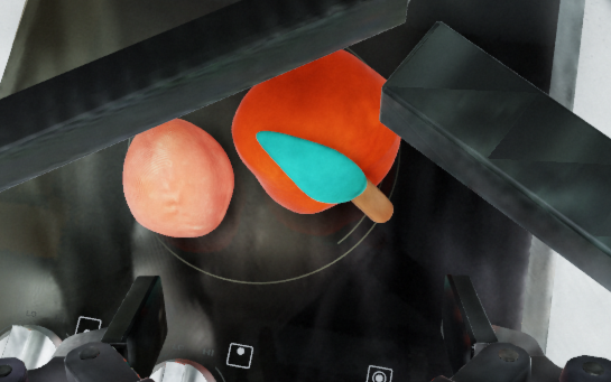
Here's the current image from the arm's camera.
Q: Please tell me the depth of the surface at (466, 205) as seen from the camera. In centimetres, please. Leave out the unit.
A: 33
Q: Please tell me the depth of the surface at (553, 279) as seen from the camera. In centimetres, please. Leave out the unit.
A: 31
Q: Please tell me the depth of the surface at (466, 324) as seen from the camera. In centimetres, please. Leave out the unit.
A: 17
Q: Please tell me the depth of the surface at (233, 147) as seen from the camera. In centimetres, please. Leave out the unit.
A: 34
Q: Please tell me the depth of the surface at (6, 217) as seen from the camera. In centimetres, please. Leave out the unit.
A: 34
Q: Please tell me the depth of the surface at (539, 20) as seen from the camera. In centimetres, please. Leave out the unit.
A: 35
